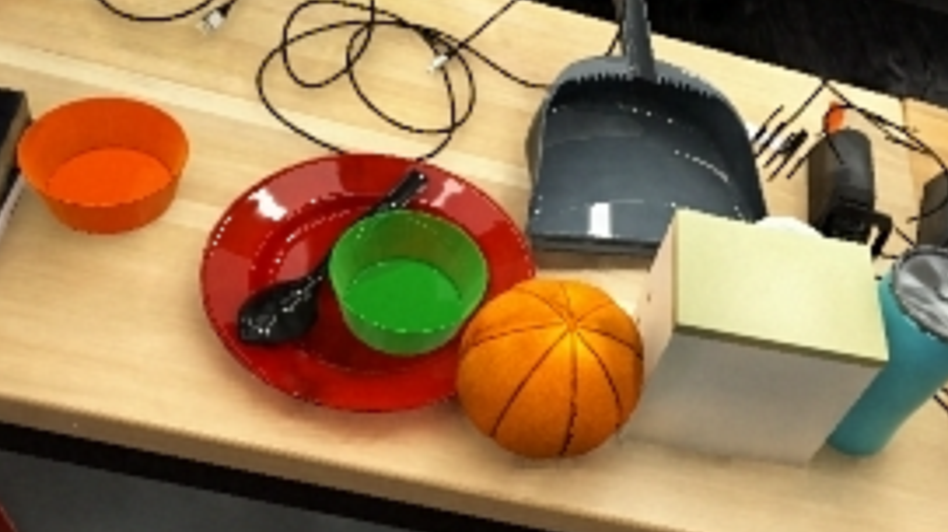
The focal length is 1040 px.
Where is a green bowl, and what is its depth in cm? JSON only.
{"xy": [404, 257], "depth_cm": 86.2}
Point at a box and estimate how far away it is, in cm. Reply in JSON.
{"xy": [739, 292], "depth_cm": 72.9}
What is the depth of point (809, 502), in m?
0.816
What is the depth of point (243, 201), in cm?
83.9
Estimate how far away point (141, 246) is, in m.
0.816
